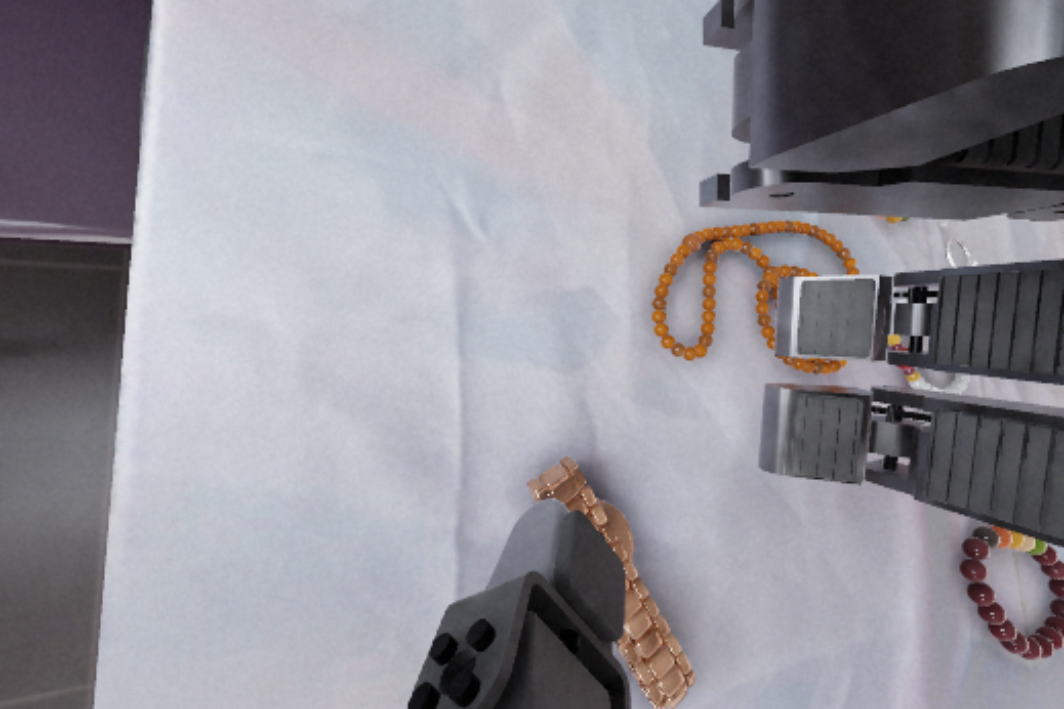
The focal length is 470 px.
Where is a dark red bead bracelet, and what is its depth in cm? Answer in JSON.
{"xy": [1052, 623], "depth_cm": 23.9}
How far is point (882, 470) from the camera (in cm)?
12.3
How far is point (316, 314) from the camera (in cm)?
14.0
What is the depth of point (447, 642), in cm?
6.9
